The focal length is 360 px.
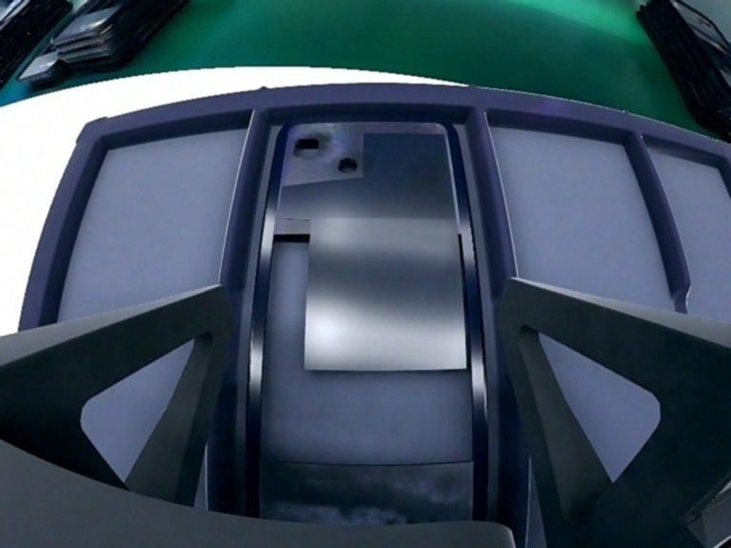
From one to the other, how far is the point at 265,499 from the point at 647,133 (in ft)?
0.721

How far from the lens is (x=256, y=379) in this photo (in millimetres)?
99

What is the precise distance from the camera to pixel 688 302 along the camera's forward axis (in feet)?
0.360

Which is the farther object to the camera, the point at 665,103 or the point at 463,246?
the point at 665,103

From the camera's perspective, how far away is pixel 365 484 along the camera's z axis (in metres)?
0.089

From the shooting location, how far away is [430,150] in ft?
0.414

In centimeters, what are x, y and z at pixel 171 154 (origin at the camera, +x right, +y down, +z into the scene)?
(-8.6, -5.3, 13.8)

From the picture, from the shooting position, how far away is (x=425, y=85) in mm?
135

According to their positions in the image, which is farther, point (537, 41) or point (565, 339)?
point (537, 41)

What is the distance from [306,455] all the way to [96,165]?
0.161 meters

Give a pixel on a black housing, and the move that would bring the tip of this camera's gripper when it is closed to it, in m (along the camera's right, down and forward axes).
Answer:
(386,247), offset (0.007, -0.016, 0.017)

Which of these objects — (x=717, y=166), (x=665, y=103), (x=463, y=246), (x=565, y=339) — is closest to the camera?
(x=565, y=339)

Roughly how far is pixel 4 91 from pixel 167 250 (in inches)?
14.80

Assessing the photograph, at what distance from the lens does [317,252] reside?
4.45 inches

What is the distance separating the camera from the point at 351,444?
0.324ft

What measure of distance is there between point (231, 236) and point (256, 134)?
0.148 ft

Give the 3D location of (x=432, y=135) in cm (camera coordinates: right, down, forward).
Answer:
(2.6, -5.3, 12.9)

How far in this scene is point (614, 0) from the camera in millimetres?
223
